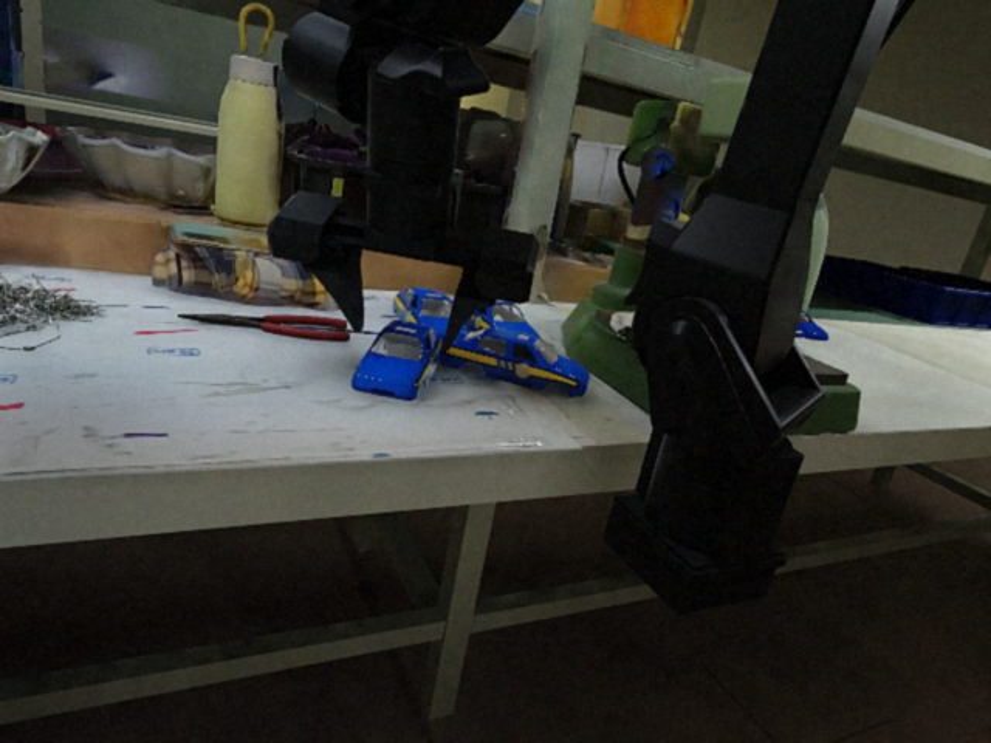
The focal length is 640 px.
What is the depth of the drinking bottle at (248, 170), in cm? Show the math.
Physical size: about 14.6 cm
Endpoints: (246, 225), (253, 82)
Apparent size = sqrt((253 - 246)^2 + (225 - 82)^2) = 143 px
Distance from the camera = focal length * physical size / apparent size = 640 * 14.6 / 143 = 65.3 cm
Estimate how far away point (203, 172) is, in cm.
71.9
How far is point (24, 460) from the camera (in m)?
0.32
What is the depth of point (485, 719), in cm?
109.7
